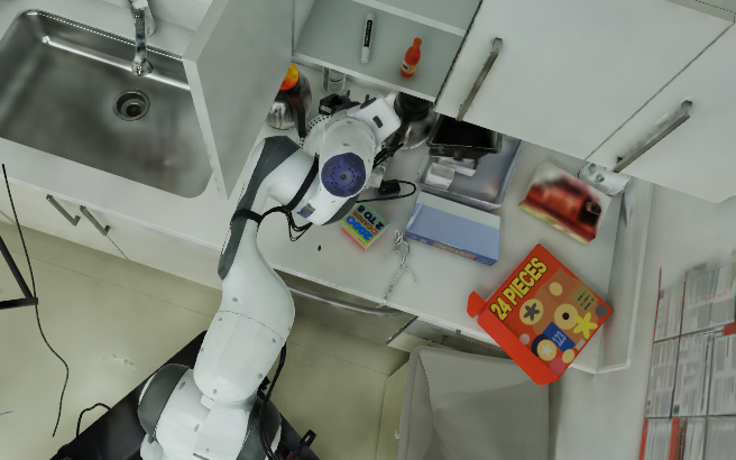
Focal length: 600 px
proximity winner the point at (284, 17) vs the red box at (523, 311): the point at (284, 17)
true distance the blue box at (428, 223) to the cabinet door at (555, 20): 0.77m
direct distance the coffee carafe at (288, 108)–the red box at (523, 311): 0.83m
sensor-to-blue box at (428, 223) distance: 1.64m
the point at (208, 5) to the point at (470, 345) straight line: 1.29m
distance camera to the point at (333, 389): 2.36m
